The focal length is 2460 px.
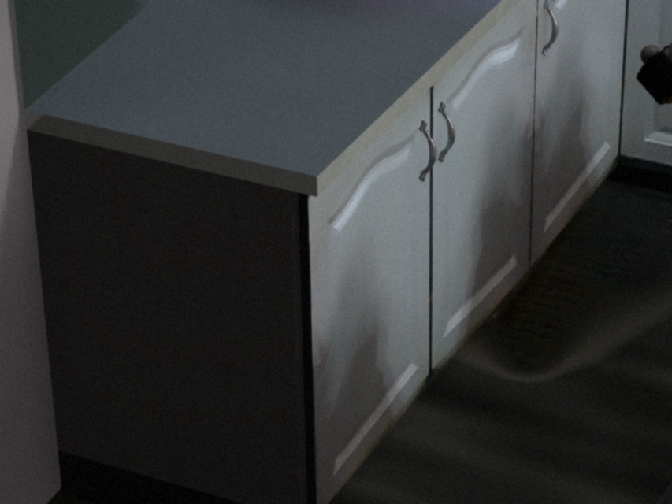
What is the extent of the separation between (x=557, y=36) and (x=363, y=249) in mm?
815

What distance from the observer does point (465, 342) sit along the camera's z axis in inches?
187.12

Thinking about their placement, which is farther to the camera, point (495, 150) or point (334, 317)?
point (495, 150)

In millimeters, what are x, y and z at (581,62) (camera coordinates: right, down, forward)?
(494, -382, 4951)

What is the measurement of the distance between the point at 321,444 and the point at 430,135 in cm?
58.2

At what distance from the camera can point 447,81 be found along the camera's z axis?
435.5 centimetres

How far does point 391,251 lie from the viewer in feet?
14.176

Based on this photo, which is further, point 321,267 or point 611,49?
point 611,49

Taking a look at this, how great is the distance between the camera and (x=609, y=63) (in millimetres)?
5105

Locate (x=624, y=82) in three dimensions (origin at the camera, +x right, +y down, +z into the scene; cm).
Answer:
(61.1, -36.0, 521.1)

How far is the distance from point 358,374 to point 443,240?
35.0cm

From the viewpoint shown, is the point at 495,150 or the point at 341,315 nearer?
the point at 341,315

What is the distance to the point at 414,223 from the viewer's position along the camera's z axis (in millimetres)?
4382

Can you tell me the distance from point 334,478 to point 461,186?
0.605 meters

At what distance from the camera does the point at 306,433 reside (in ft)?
13.849

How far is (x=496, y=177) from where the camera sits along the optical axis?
15.380ft

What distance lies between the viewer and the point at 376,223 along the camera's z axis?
4.228m
